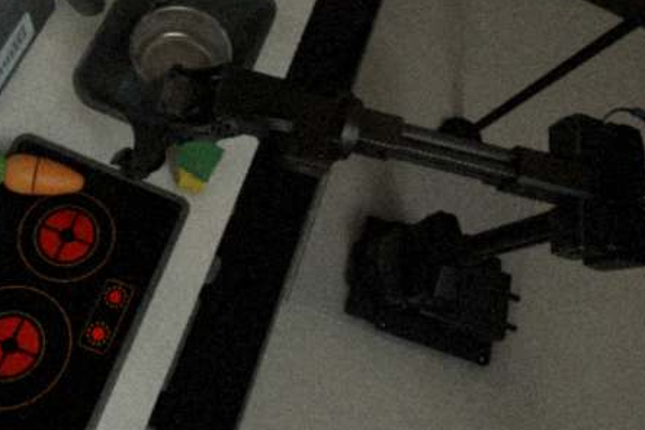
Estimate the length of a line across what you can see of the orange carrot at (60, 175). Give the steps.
Physical size ≈ 4.6 cm
Edges: (33, 175), (82, 175)
Size in the image = 82 - 33 = 49 px
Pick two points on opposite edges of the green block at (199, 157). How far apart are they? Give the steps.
Physical size ≈ 3.8 cm
Edges: (181, 146), (216, 167)
Size in the image = sqrt((216 - 181)^2 + (167 - 146)^2) = 41 px
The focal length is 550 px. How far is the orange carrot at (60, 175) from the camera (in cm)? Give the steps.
Distance from the camera = focal length * physical size / size in the image = 550 * 4.6 / 49 = 51.6 cm
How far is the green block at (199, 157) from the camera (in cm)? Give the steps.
Distance from the camera = focal length * physical size / size in the image = 550 * 3.8 / 41 = 51.0 cm
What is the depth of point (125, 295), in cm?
53.7
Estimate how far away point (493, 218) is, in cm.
79.3
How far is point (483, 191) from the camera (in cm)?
80.4
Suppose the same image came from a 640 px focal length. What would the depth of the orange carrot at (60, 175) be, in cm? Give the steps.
Distance from the camera = focal length * physical size / size in the image = 640 * 4.6 / 49 = 60.1 cm
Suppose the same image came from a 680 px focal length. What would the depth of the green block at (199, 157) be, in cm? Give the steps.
Distance from the camera = focal length * physical size / size in the image = 680 * 3.8 / 41 = 63.0 cm
